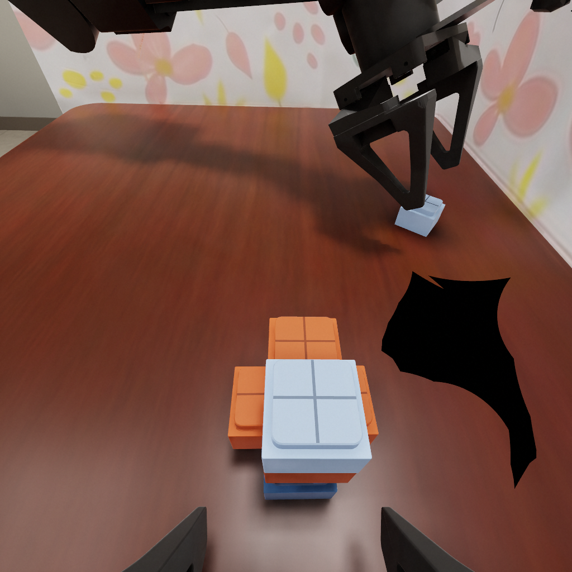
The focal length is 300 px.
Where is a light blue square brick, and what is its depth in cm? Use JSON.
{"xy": [322, 437], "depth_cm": 8.5}
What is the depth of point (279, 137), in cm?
42.8
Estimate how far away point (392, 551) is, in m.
0.09
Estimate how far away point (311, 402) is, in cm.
9.2
